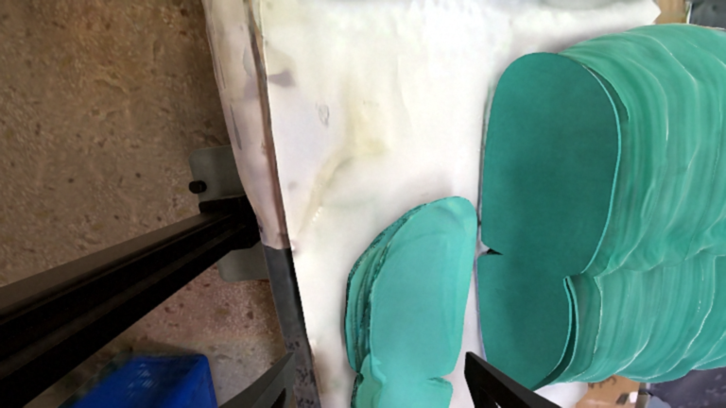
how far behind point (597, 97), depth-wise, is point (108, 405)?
~75.1 cm.
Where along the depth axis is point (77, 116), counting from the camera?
~88.4 cm.
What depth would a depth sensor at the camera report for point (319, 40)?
~15.1 cm.
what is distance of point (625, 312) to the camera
~15.0 cm.
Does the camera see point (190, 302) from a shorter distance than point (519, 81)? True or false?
False.
